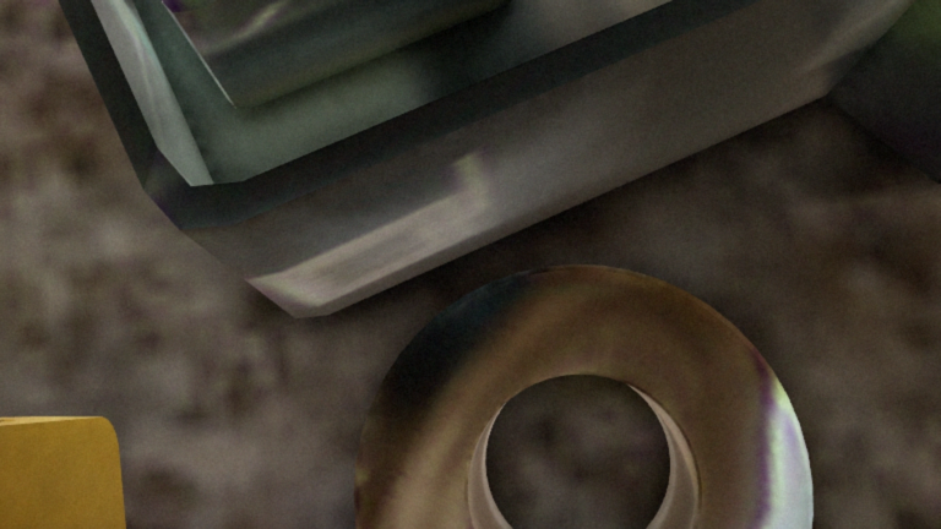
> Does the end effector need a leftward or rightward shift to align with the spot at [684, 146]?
right
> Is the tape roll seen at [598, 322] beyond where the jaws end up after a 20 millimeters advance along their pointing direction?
yep
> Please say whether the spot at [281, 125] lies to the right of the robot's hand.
nope
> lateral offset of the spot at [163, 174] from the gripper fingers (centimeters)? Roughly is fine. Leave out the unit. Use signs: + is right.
-3
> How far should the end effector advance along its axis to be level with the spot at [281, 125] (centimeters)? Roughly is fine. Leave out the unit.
4
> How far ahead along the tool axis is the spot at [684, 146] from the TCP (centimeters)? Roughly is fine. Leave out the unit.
6
